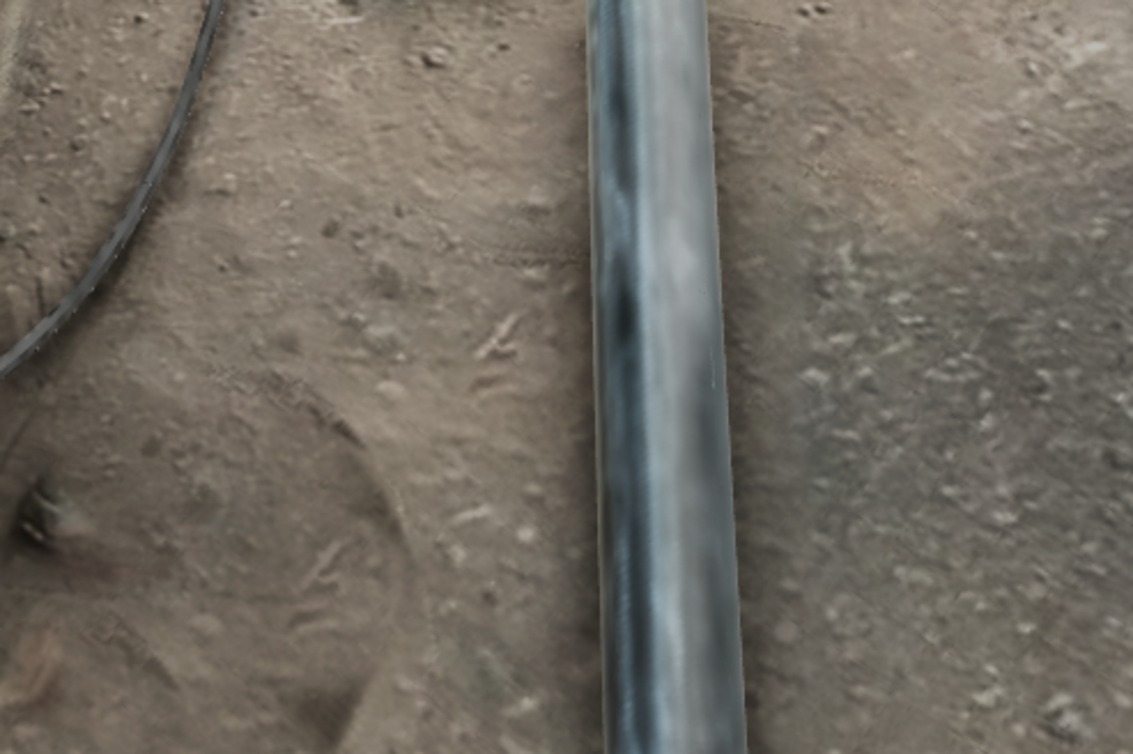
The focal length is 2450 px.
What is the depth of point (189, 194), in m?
1.035
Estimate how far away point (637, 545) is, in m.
0.887
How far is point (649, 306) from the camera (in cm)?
93.2
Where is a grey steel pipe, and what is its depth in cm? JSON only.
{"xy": [686, 566], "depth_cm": 87.9}
